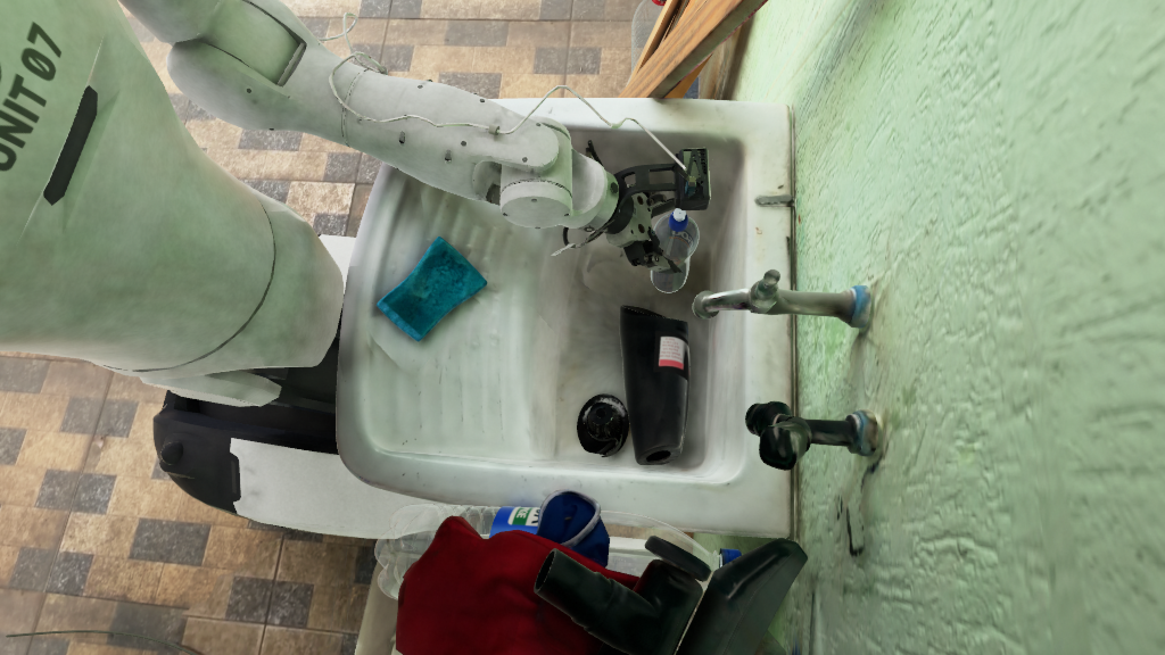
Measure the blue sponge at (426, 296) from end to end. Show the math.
Real size ≈ 11.6 cm
Edges: (397, 326), (465, 258)
Apparent size = √((465 − 397)² + (326 − 258)²) = 96 px
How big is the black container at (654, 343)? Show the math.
Real size ≈ 22.8 cm
Edges: (654, 311), (654, 465)
Apparent size = 465 − 311 = 154 px
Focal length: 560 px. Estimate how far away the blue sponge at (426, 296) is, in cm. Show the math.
Depth = focal length × real size ÷ apparent size = 560 × 11.6 ÷ 96 = 67.7 cm
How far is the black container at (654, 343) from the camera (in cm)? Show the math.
Depth = focal length × real size ÷ apparent size = 560 × 22.8 ÷ 154 = 82.9 cm
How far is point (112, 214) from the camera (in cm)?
36.0
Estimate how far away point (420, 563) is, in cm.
45.2
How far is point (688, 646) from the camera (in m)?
0.448
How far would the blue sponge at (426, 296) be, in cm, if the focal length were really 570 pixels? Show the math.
Depth = focal length × real size ÷ apparent size = 570 × 11.6 ÷ 96 = 68.9 cm
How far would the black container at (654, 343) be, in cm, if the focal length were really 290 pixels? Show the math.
Depth = focal length × real size ÷ apparent size = 290 × 22.8 ÷ 154 = 42.9 cm
